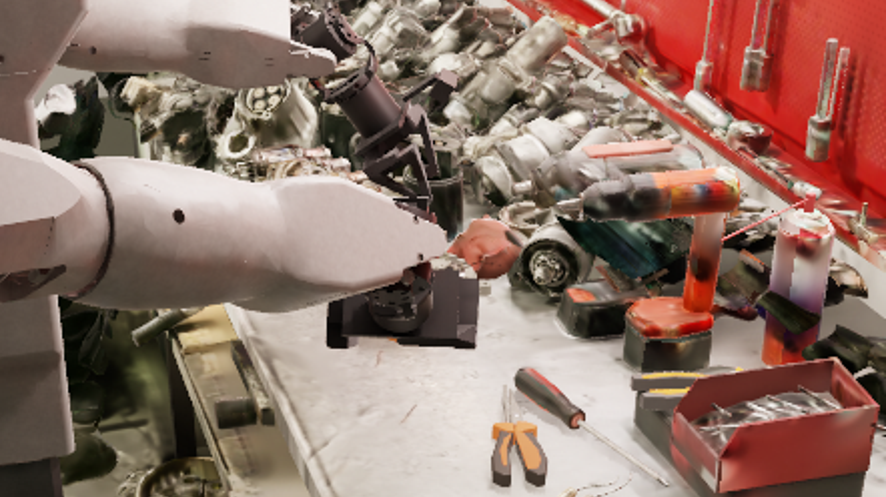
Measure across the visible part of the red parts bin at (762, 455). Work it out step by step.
Actual span ~ 18.4 cm
Edges: (671, 440), (879, 409)
Apparent span = sqrt((879 - 671)**2 + (440 - 409)**2) = 210 px
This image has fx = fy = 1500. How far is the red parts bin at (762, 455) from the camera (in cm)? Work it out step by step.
Depth = focal length * actual span / apparent span = 1500 * 18.4 / 210 = 131.4 cm
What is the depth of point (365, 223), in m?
1.139
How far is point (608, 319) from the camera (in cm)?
170.7
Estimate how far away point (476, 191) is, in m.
2.029
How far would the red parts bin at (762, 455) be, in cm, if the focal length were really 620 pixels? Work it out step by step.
Depth = focal length * actual span / apparent span = 620 * 18.4 / 210 = 54.3 cm
